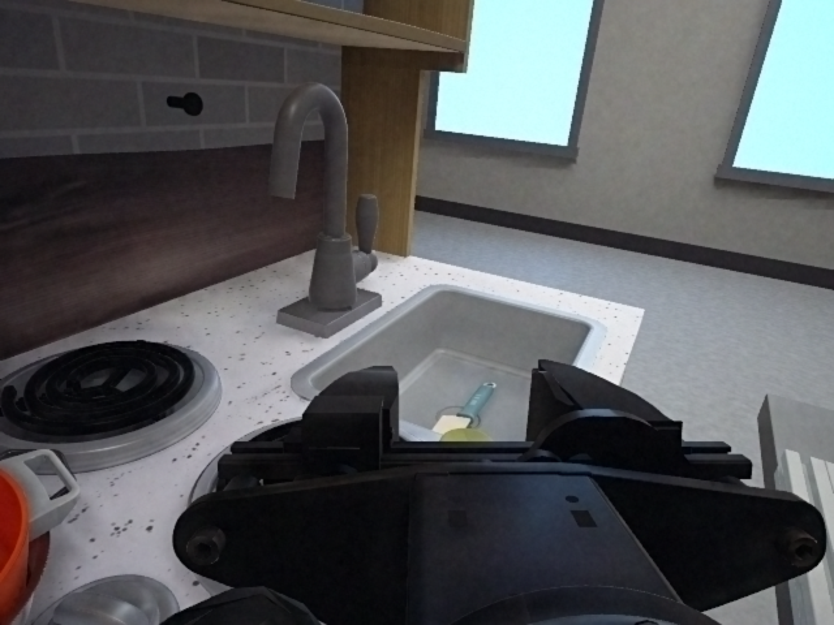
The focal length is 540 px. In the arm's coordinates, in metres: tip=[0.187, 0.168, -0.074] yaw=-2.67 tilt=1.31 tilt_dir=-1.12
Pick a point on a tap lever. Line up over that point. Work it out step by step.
Tap lever: pixel (365, 206)
Spot straight below the gripper: (460, 443)
Gap right in the picture ≈ -0.058 m
Gap up in the picture ≈ 0.363 m
Picture right, in the arm's axes = (cos(yaw), sin(yaw)) = (cos(-2.67), sin(-2.67)) = (-0.891, -0.454)
Picture up, in the arm's axes = (-sin(yaw), cos(yaw)) = (0.454, -0.891)
Move = gap right × picture right + gap up × picture up = -0.058 × (-0.891, -0.454) + 0.363 × (0.454, -0.891) = (0.216, -0.297) m
Target = tip + move = (0.187, 0.168) + (0.216, -0.297) = (0.403, -0.129) m
Length of the move = √(0.216² + (-0.297)²) = 0.367 m
Lined up already (within 0.02 m)? 0.367 ≥ 0.02, so no
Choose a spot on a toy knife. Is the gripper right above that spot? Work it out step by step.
Toy knife: pixel (486, 392)
Spot straight below the gripper: (460, 443)
Gap right in the picture ≈ 0.065 m
Gap up in the picture ≈ 0.304 m
Picture right, in the arm's axes = (cos(yaw), sin(yaw)) = (cos(-2.67), sin(-2.67)) = (-0.891, -0.454)
Picture up, in the arm's axes = (-sin(yaw), cos(yaw)) = (0.454, -0.891)
Move = gap right × picture right + gap up × picture up = 0.065 × (-0.891, -0.454) + 0.304 × (0.454, -0.891) = (0.080, -0.300) m
Target = tip + move = (0.187, 0.168) + (0.080, -0.300) = (0.267, -0.132) m
Length of the move = √(0.080² + (-0.300)²) = 0.310 m
Lined up (within 0.02 m)? 0.310 ≥ 0.02, so no
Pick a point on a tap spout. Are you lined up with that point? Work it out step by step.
Tap spout: pixel (335, 168)
Spot straight below the gripper: (460, 443)
Gap right in the picture ≈ -0.080 m
Gap up in the picture ≈ 0.317 m
Picture right, in the arm's axes = (cos(yaw), sin(yaw)) = (cos(-2.67), sin(-2.67)) = (-0.891, -0.454)
Picture up, in the arm's axes = (-sin(yaw), cos(yaw)) = (0.454, -0.891)
Move = gap right × picture right + gap up × picture up = -0.080 × (-0.891, -0.454) + 0.317 × (0.454, -0.891) = (0.215, -0.246) m
Target = tip + move = (0.187, 0.168) + (0.215, -0.246) = (0.402, -0.078) m
Length of the move = √(0.215² + (-0.246)²) = 0.327 m
Lined up (within 0.02 m)? 0.327 ≥ 0.02, so no
